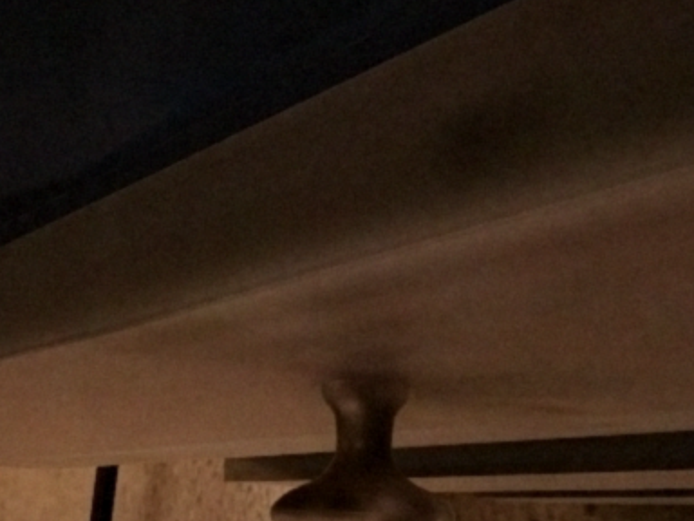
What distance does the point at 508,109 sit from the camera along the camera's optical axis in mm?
62

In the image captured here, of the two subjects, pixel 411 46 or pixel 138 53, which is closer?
pixel 411 46

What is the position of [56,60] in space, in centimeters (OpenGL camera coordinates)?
(-13.8, 9.4, -39.5)

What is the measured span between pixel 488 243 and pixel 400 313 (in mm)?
24

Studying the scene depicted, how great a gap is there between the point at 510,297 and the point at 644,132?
1.13 inches

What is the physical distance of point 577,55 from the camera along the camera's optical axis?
5.8 cm

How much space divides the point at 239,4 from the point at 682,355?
0.826ft

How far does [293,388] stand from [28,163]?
28.1cm

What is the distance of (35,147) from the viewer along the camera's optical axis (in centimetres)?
37.8

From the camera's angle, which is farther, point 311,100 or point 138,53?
point 138,53

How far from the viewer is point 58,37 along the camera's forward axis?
0.399 metres

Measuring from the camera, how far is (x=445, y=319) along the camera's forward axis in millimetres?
88

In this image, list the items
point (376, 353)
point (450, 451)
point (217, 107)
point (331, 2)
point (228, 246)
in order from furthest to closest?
point (450, 451), point (217, 107), point (331, 2), point (376, 353), point (228, 246)

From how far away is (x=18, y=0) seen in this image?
1.272 ft

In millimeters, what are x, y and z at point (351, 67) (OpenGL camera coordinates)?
(1, 24, -103)

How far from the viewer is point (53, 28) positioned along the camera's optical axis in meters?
0.398

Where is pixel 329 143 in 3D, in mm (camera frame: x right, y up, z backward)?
(-2, 11, -76)

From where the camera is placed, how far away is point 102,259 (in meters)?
0.103

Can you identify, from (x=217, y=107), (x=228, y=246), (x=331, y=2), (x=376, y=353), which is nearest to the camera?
(x=228, y=246)

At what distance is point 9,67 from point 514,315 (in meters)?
0.350

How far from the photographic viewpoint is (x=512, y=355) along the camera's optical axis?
0.344ft

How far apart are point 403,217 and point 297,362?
0.168 ft
